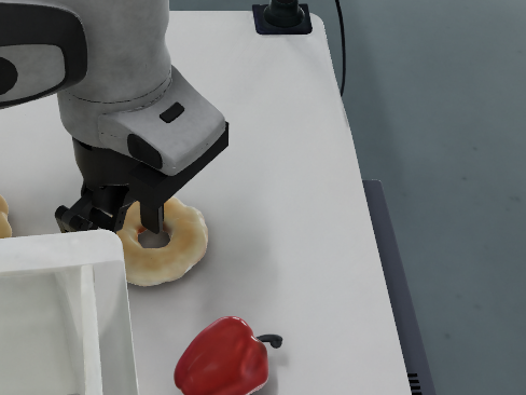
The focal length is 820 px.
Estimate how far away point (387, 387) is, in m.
0.699
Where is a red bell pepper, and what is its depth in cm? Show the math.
Position in the image: (226, 359)
Edges: (188, 345), (267, 380)
Apparent span = √((267 - 188)² + (380 - 345)²) = 86 px
Real span ≈ 6.9 cm
Depth = focal length × real span / apparent span = 820 × 6.9 / 86 = 65.8 cm
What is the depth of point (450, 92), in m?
2.168
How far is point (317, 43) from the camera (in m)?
1.058
